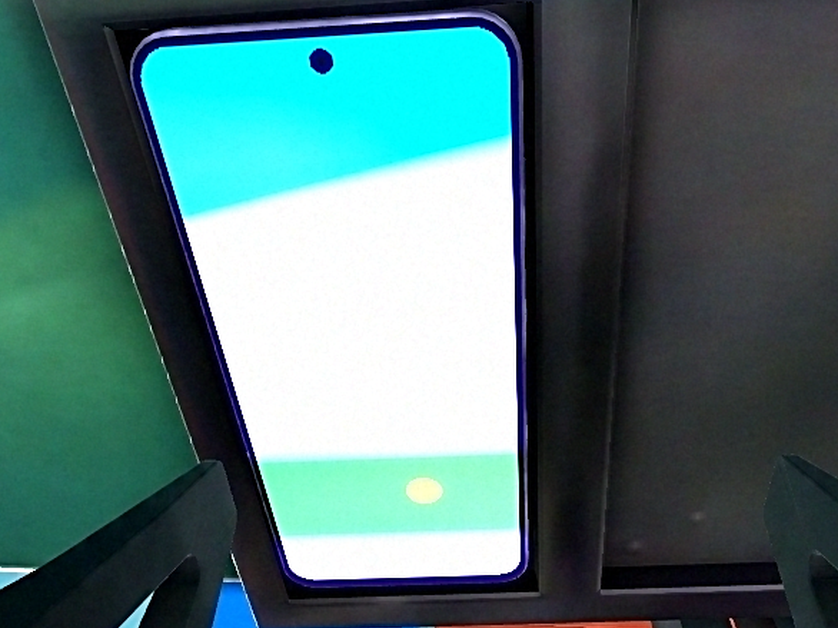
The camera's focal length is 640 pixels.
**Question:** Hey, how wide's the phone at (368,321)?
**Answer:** about 75 mm

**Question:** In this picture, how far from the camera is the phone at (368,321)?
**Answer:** about 149 mm

